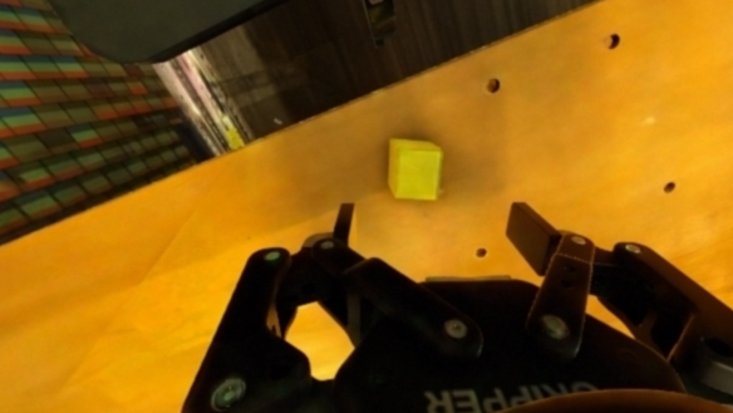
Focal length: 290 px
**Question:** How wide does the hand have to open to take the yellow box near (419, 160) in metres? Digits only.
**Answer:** 0.036

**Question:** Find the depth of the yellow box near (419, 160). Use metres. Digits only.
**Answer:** 0.179

